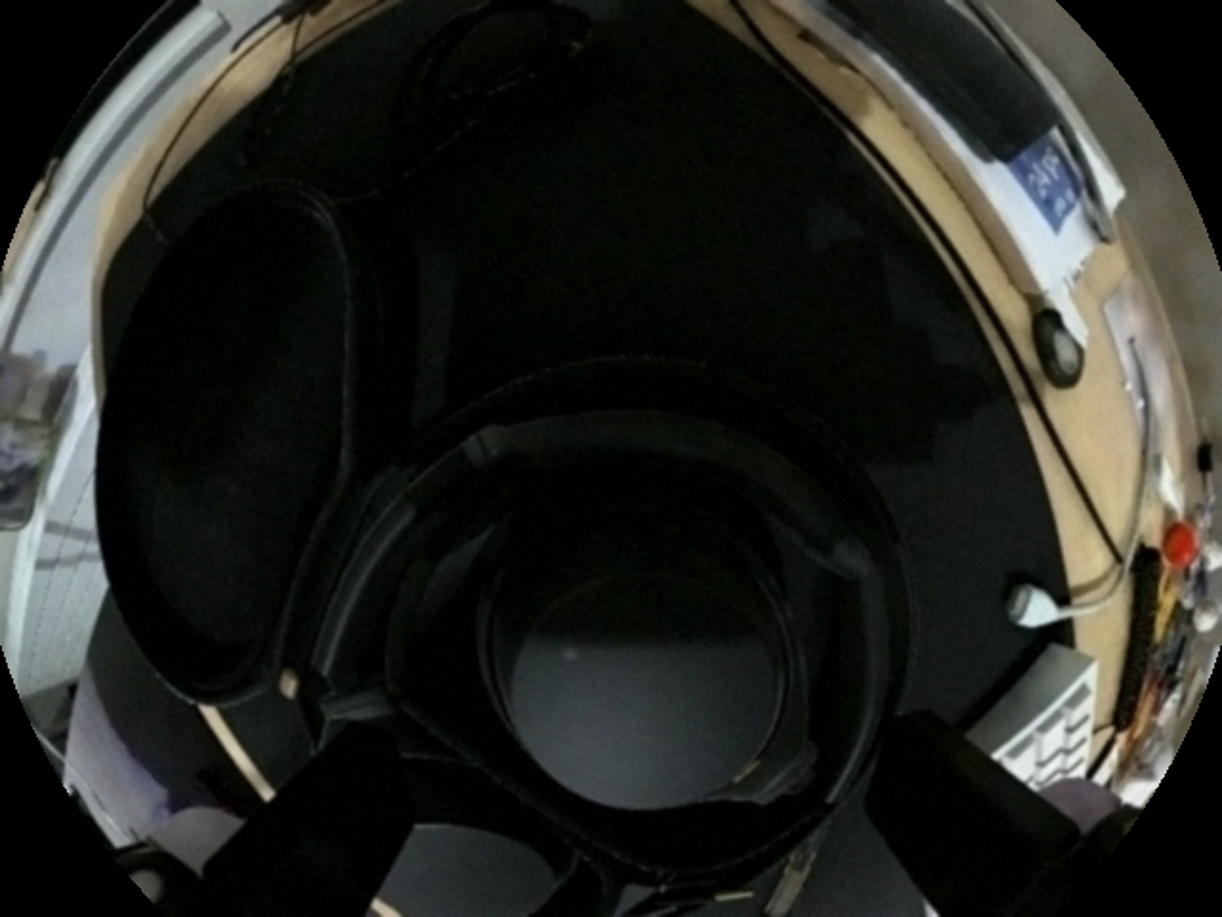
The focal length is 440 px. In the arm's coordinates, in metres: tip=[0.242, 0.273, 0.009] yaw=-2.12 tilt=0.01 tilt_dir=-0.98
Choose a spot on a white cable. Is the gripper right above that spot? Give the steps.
White cable: pixel (1037, 606)
Going straight down, the gripper lands at: (638, 711)
Offset right in the picture ≈ 0.185 m
Offset up in the picture ≈ -0.012 m (measured parallel to the ground, though from here the point appears above the landing spot)
Picture right, in the arm's axes = (cos(yaw), sin(yaw)) = (cos(-2.12), sin(-2.12)) = (-0.522, -0.853)
Picture up, in the arm's axes = (-sin(yaw), cos(yaw)) = (0.853, -0.522)
Move = offset right · picture right + offset up · picture up = 0.185 · (-0.522, -0.853) + (-0.012) · (0.853, -0.522) = (-0.107, -0.152) m
Goal = tip + move = (0.242, 0.273) + (-0.107, -0.152) = (0.135, 0.121) m
Length of the move = √((-0.107)² + (-0.152)²) = 0.186 m
Lined up (within 0.02 m)? 0.186 ≥ 0.02, so no
